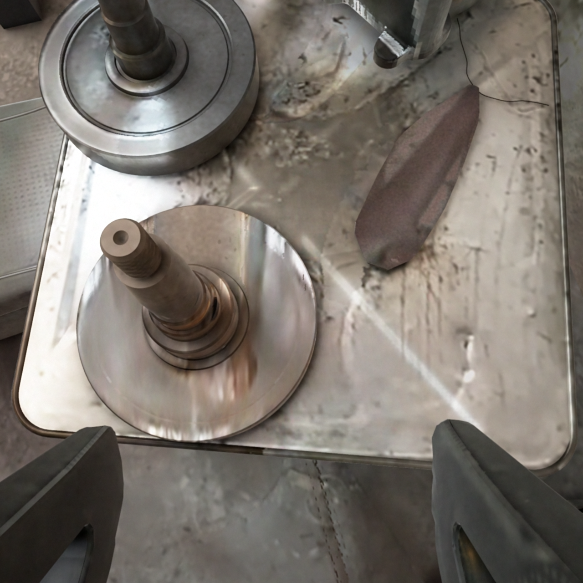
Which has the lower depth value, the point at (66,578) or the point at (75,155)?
The point at (66,578).

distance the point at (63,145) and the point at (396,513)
About 38.2 centimetres.

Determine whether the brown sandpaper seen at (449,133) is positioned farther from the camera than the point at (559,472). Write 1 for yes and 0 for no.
0

